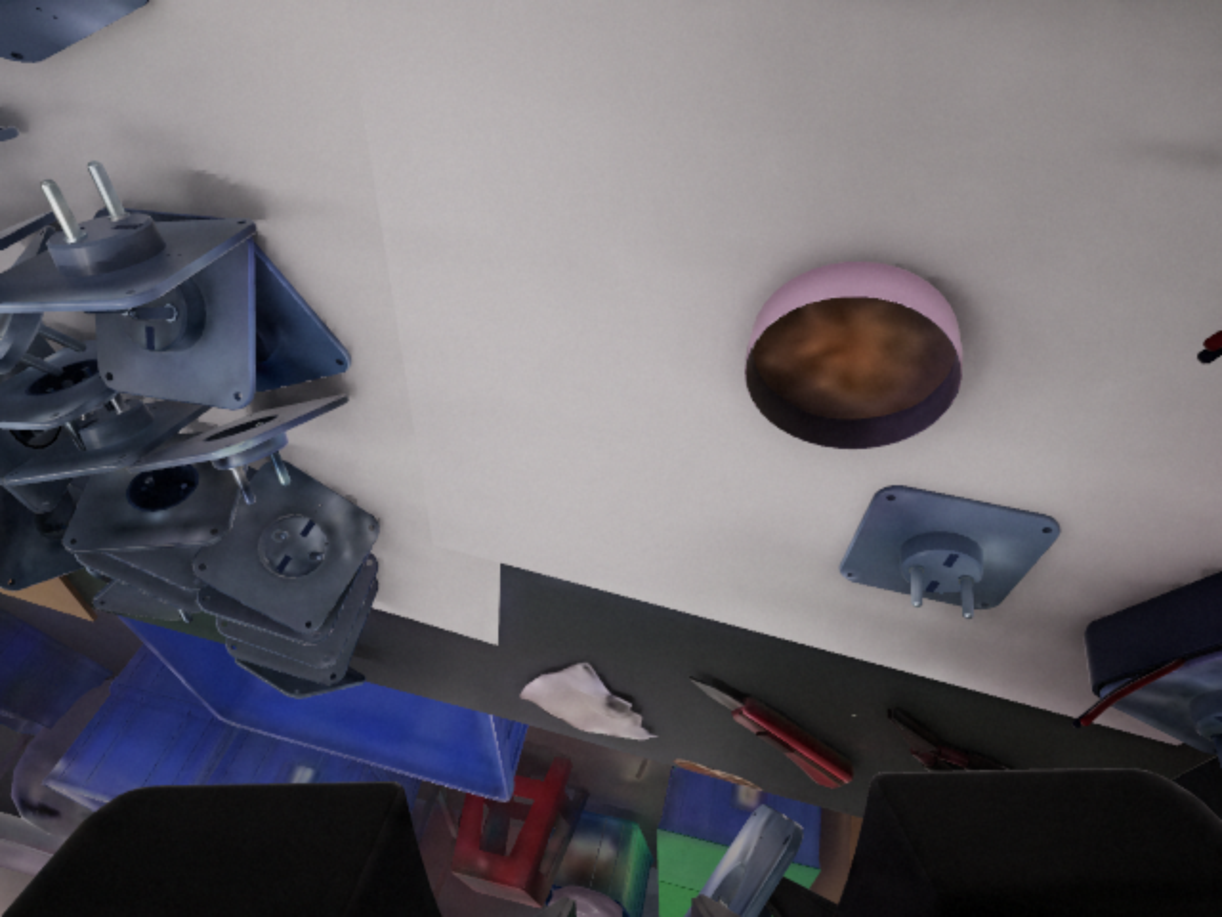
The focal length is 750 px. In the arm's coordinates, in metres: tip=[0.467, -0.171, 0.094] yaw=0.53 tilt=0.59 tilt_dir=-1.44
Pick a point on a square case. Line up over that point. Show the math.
Square case: pixel (1158, 625)
Spot straight below the gripper: (746, 354)
Error right in the picture ≈ 0.162 m
Error up in the picture ≈ -0.088 m
Picture right, in the arm's axes = (cos(yaw), sin(yaw)) = (cos(0.53), sin(0.53)) = (0.863, 0.506)
Picture up, in the arm's axes = (-sin(yaw), cos(yaw)) = (-0.506, 0.863)
Move = error right * picture right + error up * picture up = 0.162 * (0.863, 0.506) + (-0.088) * (-0.506, 0.863) = (0.184, 0.006) m
Target = tip + move = (0.467, -0.171) + (0.184, 0.006) = (0.651, -0.165) m
Distance to move = sqrt(0.184^2 + 0.006^2) = 0.184 m
Lined up already (within 0.02 m)? 0.184 >= 0.02, so no
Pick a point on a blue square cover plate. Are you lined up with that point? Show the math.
Blue square cover plate: pixel (249, 444)
Spot straight below the gripper: (746, 354)
Error right in the picture ≈ -0.163 m
Error up in the picture ≈ -0.029 m
Picture right, in the arm's axes = (cos(yaw), sin(yaw)) = (cos(0.53), sin(0.53)) = (0.863, 0.506)
Picture up, in the arm's axes = (-sin(yaw), cos(yaw)) = (-0.506, 0.863)
Move = error right * picture right + error up * picture up = -0.163 * (0.863, 0.506) + (-0.029) * (-0.506, 0.863) = (-0.126, -0.108) m
Target = tip + move = (0.467, -0.171) + (-0.126, -0.108) = (0.341, -0.279) m
Distance to move = sqrt((-0.126)^2 + (-0.108)^2) = 0.166 m
Lined up (within 0.02 m)? 0.166 >= 0.02, so no
